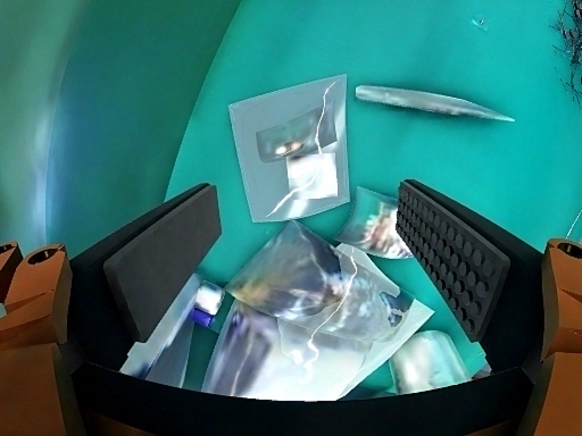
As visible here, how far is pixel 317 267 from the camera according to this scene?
0.148 metres

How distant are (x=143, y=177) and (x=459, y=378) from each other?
0.246m

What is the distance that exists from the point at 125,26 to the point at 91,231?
0.154m

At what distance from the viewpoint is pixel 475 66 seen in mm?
117

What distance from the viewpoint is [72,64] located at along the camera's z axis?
130mm

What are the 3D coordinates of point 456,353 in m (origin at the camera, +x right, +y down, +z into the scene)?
(0.122, 0.100, 0.157)

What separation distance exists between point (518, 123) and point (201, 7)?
0.209 meters

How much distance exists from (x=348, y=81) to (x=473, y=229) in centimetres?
11.0

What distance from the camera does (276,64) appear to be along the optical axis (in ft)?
0.421

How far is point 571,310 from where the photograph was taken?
1.6cm

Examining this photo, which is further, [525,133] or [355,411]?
[525,133]

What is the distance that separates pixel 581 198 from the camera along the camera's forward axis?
0.134m

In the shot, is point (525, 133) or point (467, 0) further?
point (525, 133)

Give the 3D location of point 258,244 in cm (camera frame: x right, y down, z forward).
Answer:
(-2.0, 1.6, 16.6)

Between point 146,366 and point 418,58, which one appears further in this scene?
point 418,58

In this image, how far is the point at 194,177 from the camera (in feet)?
0.503

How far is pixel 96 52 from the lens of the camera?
12.8 centimetres

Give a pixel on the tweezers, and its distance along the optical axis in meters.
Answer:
[376, 93], 0.127 meters
